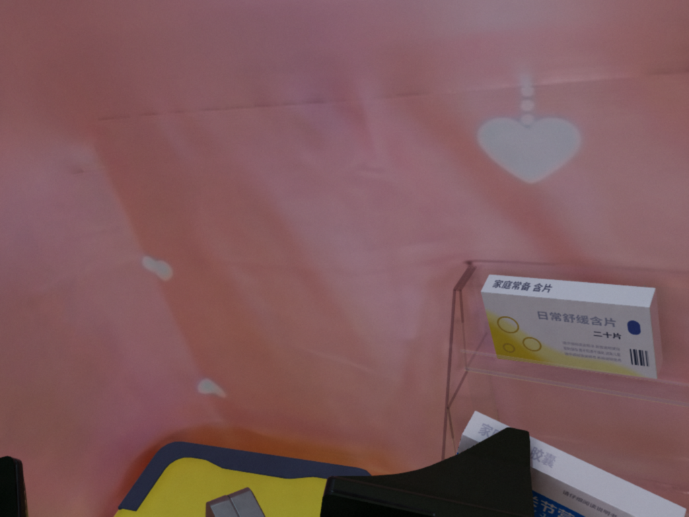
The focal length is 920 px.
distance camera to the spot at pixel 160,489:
763 mm.
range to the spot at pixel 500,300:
571 mm.
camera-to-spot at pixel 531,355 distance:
590 mm.
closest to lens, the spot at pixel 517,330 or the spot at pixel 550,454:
The spot at pixel 550,454.
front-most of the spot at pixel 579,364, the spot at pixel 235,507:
The spot at pixel 235,507.
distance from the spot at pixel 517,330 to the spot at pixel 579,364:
44 mm.
